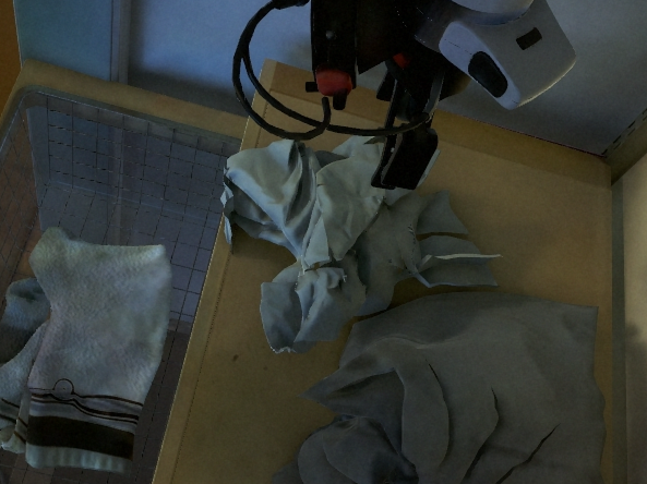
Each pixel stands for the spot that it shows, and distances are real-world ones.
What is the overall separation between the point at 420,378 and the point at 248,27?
320 millimetres

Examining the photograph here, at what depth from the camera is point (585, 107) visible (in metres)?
1.040

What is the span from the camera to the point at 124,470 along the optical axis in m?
1.017

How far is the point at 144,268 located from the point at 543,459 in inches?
23.46

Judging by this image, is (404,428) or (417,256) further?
(417,256)

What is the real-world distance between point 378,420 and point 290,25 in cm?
51.4

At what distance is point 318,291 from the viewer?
749mm

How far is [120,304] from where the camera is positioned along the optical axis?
3.565 ft

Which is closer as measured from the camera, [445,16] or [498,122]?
[445,16]

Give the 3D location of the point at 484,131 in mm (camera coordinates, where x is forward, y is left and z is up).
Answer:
(1016, -195, 134)

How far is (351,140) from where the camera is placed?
0.872 meters

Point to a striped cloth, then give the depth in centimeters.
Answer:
[56,418], 99.9 centimeters

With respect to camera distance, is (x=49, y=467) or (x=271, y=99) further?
(x=49, y=467)

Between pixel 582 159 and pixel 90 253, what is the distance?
0.638m

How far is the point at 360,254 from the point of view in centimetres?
79.4

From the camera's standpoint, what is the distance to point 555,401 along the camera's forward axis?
0.783 metres

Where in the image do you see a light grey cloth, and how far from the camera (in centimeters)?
[268, 210], 78.3 centimeters

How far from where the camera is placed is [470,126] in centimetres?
101.3

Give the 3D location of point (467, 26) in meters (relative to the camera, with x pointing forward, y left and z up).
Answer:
(0.534, -0.091, 0.137)
